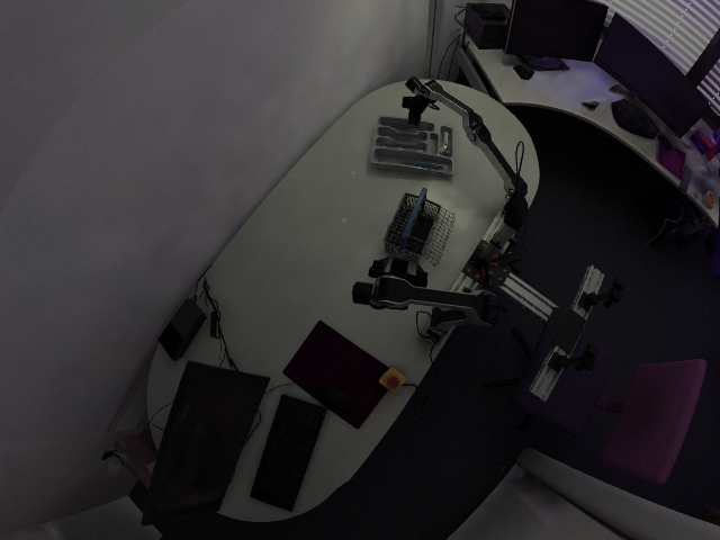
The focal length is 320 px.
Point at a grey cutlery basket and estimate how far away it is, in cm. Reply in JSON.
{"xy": [410, 223], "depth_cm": 101.9}
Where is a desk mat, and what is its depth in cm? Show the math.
Position in the image: (317, 356)
Edge pixels: (300, 347), (379, 402)
Span in pixels = √((379 - 300)² + (402 - 347)²) = 96 px
Real span ≈ 35.4 cm
Distance = focal length × real span / span in pixels = 320 × 35.4 / 96 = 118.0 cm
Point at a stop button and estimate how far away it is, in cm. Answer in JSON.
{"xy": [394, 376], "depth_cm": 101.2}
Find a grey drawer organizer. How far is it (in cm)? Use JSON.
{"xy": [432, 150], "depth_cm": 133.8}
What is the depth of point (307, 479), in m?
1.000
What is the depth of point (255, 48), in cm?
81.6
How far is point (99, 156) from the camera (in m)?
0.607
